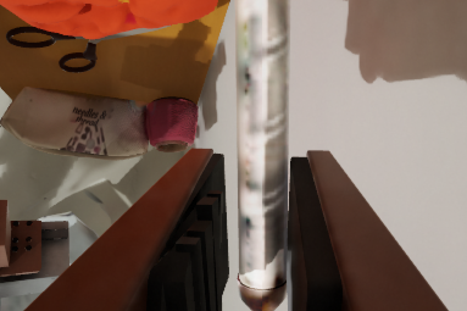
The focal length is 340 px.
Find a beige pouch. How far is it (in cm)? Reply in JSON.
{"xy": [96, 128], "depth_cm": 56.0}
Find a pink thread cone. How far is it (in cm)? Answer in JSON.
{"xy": [181, 131], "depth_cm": 59.1}
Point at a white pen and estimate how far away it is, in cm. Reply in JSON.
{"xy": [266, 239], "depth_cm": 6.3}
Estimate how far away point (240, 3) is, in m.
0.056
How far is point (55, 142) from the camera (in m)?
0.533
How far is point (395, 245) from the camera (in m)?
0.034
